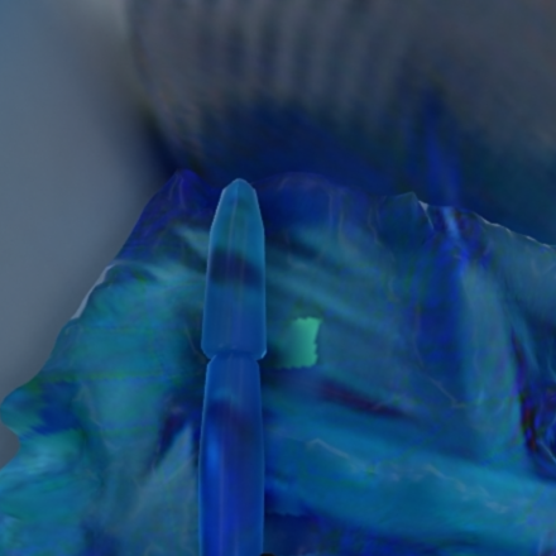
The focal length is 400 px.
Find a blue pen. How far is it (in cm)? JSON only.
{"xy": [225, 307], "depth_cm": 8.6}
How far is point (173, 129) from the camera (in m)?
0.105
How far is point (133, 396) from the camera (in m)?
0.092
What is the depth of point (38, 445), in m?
0.079
